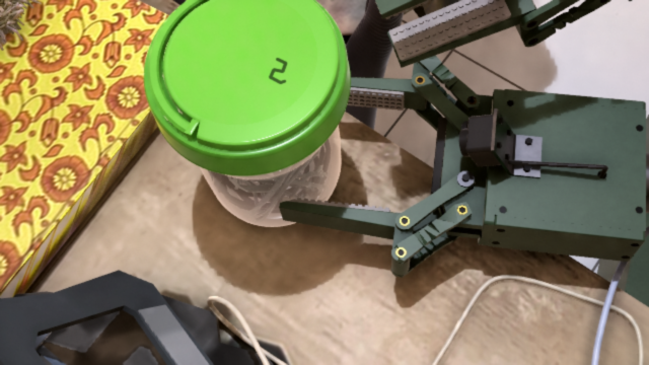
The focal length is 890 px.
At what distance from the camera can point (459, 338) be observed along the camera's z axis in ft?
1.829

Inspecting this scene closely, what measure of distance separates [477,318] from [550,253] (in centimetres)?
6.5

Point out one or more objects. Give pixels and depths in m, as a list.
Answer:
- white cable [507, 278]: 0.568 m
- pale charging cable [606, 302]: 0.548 m

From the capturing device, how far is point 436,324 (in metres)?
0.562

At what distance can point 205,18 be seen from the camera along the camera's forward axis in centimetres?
48.8

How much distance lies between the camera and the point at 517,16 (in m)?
0.501

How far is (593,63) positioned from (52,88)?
116.1 centimetres

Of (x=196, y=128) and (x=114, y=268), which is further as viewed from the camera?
(x=114, y=268)

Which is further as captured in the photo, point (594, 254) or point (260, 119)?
point (594, 254)

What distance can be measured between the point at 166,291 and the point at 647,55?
1.222 m

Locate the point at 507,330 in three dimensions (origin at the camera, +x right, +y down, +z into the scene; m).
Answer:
(0.115, 0.093, 0.558)

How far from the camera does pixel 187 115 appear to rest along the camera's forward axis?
46.7cm

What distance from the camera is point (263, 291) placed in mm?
579

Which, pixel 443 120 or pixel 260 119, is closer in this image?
pixel 260 119

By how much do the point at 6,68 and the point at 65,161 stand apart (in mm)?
92

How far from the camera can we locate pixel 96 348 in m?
0.558

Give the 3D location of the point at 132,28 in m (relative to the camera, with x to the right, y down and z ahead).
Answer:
(-0.138, -0.110, 0.636)

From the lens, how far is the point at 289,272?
583 mm
